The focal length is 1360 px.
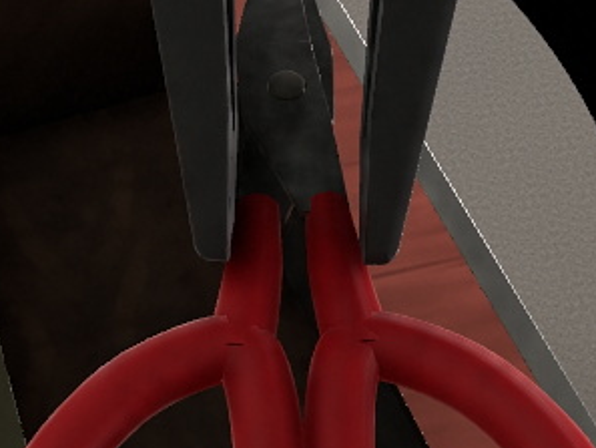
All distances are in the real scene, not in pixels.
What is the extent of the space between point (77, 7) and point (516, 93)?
117.2 centimetres

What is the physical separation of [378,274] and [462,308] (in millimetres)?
26

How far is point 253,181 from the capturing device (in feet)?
0.550

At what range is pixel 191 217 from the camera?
0.496ft

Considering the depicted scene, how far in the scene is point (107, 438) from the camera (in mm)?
144

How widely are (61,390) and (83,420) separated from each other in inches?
7.86

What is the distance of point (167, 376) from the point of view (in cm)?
14.7

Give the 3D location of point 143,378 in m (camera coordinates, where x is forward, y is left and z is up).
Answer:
(0.146, 0.017, -0.017)

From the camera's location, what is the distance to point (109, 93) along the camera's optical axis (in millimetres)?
391

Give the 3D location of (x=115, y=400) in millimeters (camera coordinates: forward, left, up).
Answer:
(145, 20, -19)

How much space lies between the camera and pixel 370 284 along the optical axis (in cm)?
15.6

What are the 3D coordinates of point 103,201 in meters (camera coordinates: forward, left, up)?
(0.374, 0.054, 0.006)

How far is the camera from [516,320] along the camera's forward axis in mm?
390

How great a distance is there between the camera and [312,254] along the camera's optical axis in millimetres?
159

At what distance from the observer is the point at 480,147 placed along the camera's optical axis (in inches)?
56.86
